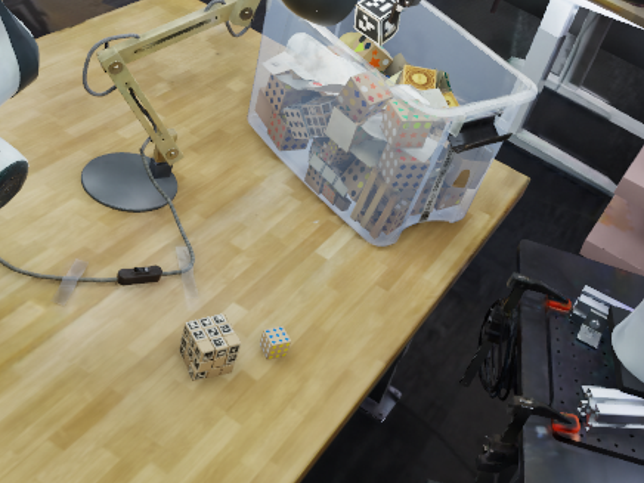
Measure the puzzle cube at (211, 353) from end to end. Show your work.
Actual span: about 7.9 cm
Opposite edges: (202, 317), (217, 376)
Span in the image = sqrt((217 - 202)^2 + (376 - 317)^2) = 61 px
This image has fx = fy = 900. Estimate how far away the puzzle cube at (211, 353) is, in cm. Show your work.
Depth = focal length * actual span / span in the image = 900 * 7.9 / 61 = 116.6 cm
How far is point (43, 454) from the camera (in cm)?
101.7
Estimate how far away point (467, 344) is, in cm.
246.6
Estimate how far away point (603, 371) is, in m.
1.348
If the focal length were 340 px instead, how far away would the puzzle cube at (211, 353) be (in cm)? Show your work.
Depth = focal length * actual span / span in the image = 340 * 7.9 / 61 = 44.0 cm
